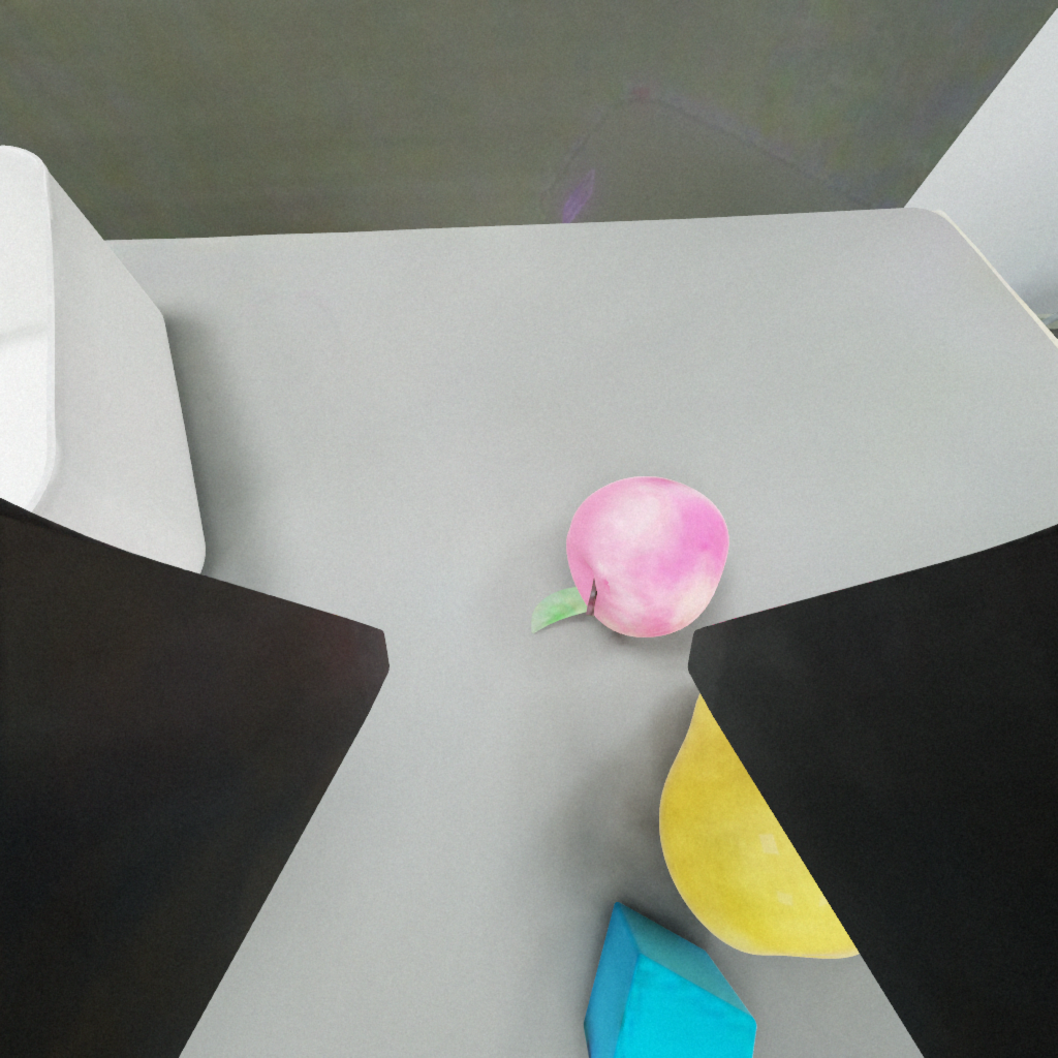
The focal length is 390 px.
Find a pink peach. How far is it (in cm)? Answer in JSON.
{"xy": [622, 570], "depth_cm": 15.2}
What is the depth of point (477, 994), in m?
0.15
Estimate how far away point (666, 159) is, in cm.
44.3
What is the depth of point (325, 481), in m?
0.24
